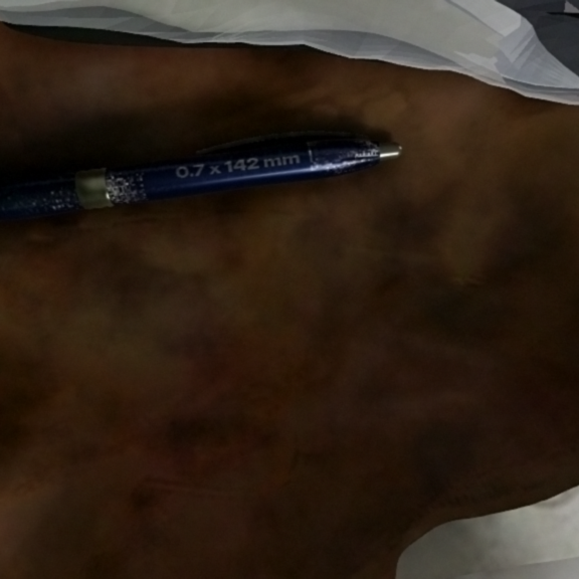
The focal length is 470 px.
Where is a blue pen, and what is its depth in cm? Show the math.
Position in the image: (178, 177)
Edge pixels: (144, 161), (150, 202)
Apparent span = √((150 − 144)² + (202 − 161)²) = 41 px
True span ≈ 1.1 cm
Distance = focal length × true span / apparent span = 470 × 1.1 / 41 = 12.6 cm
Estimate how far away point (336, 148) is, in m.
0.128
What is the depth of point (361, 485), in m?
0.111
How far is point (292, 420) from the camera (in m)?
0.127
